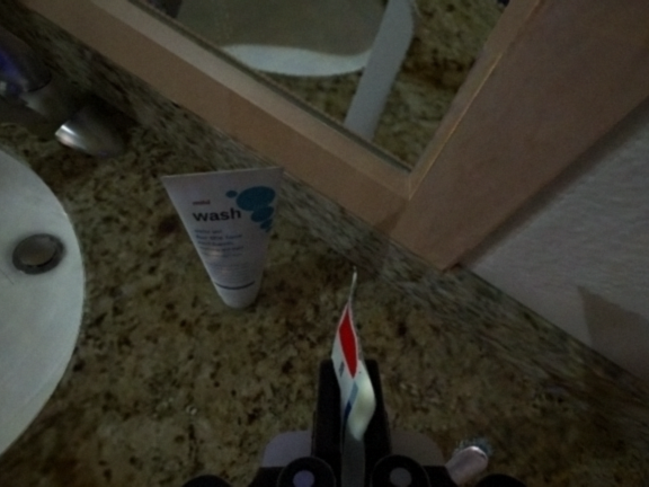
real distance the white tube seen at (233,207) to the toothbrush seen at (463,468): 0.177 m
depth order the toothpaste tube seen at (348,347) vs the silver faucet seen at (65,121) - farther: The silver faucet
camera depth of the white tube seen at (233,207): 0.228 m
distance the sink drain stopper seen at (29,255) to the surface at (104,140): 0.209 m
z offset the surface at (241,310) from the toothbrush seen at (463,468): 0.190 m
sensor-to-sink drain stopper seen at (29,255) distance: 0.503 m
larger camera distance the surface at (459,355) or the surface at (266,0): The surface at (459,355)
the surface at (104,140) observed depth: 0.409 m
